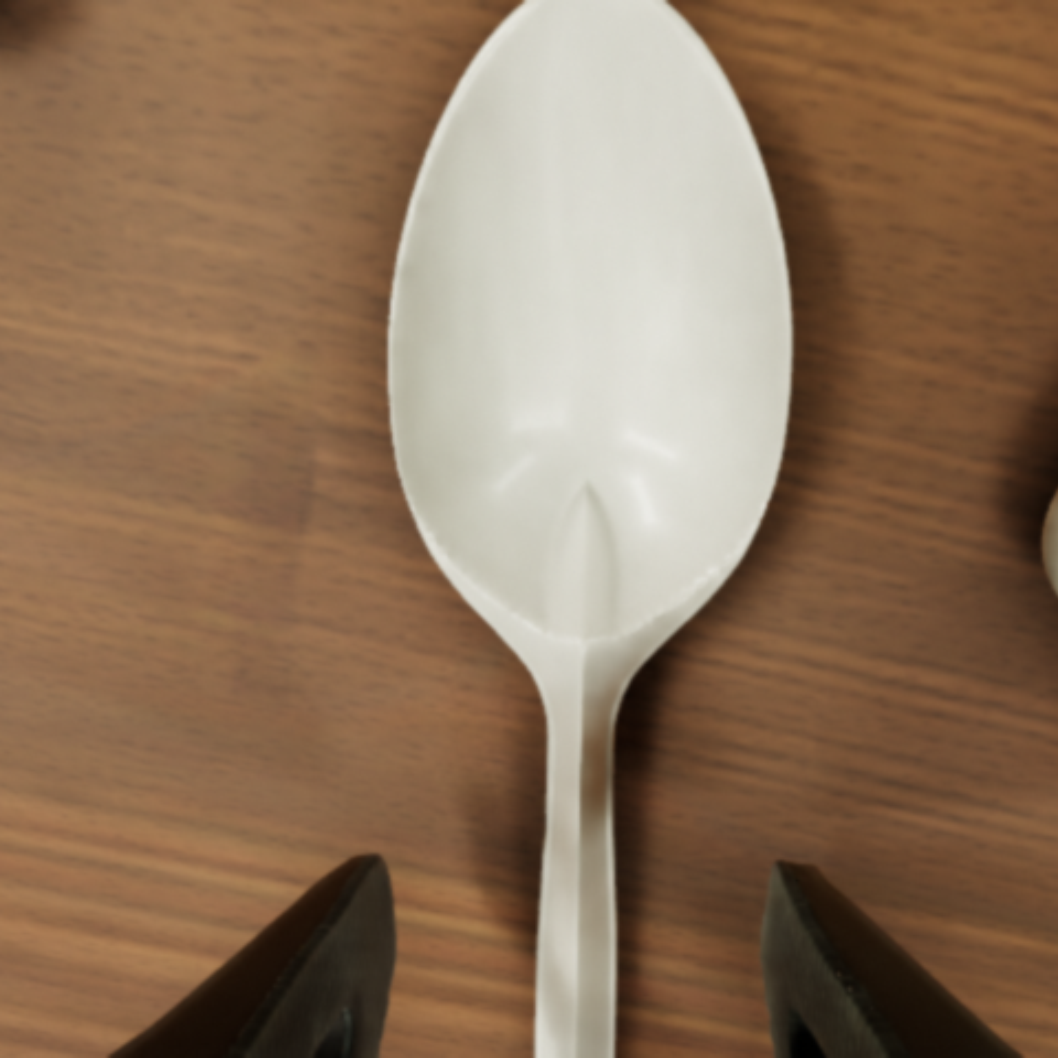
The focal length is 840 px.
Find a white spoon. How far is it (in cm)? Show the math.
Position in the image: (574, 342)
Edge pixels: (418, 529), (756, 529)
Size in the image = 756 - 418 = 338 px
Actual size ~ 3.3 cm
Distance from the camera = focal length * actual size / size in the image = 840 * 3.3 / 338 = 8.2 cm
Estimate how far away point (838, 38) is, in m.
0.08
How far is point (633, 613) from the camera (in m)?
0.09
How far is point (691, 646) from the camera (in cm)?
9.8
